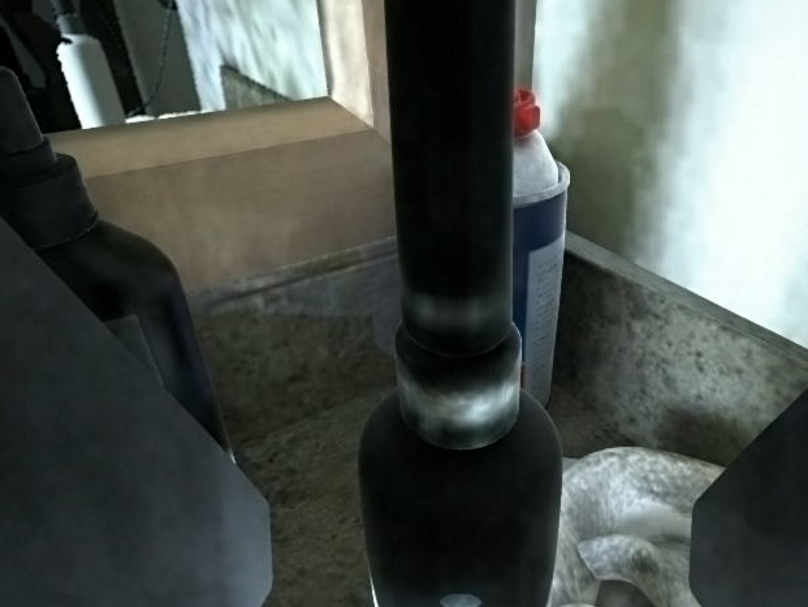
Operator: Q: fingertip offset to point <60, 266> in gripper frame (metres)?
Robot: 0.106 m left; 0.034 m up; 0.079 m forward
Operator: Estimate the left/right move needed to align the gripper with point <225, 233>. (Unit: metres)
Robot: 0.097 m left
Operator: Does the TCP fall short of point <225, 233> after 0.065 m along its heading? Return a boolean.
Robot: True
Operator: How much higher or lower than the tool line is point <225, 233>, as seen by the wrist camera (metres)?
Robot: 0.046 m up
